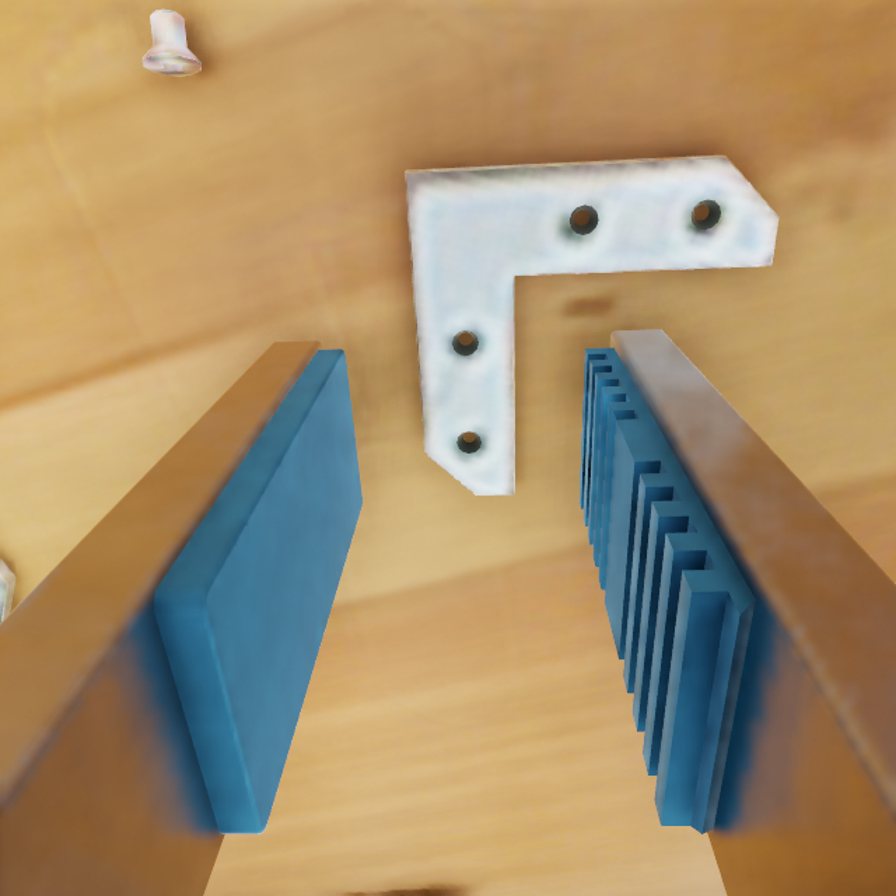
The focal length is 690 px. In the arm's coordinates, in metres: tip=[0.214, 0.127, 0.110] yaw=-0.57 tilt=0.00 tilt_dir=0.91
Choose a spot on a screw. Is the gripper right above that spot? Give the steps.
Screw: at (171, 51)
Where the gripper would land: (468, 392)
Gap right in the image ≈ -0.031 m
Gap up in the image ≈ 0.042 m
Image right, in the arm's axes = (cos(yaw), sin(yaw)) = (cos(-0.57), sin(-0.57)) = (0.842, -0.540)
Image up, in the arm's axes = (-sin(yaw), cos(yaw)) = (0.540, 0.842)
Move = gap right × image right + gap up × image up = -0.031 × (0.842, -0.540) + 0.042 × (0.540, 0.842) = (-0.003, 0.052) m
Goal = tip + move = (0.214, 0.127) + (-0.003, 0.052) = (0.211, 0.179) m
Length of the move = √((-0.003)² + 0.052²) = 0.052 m
Lined up (within 0.02 m)? 0.052 ≥ 0.02, so no
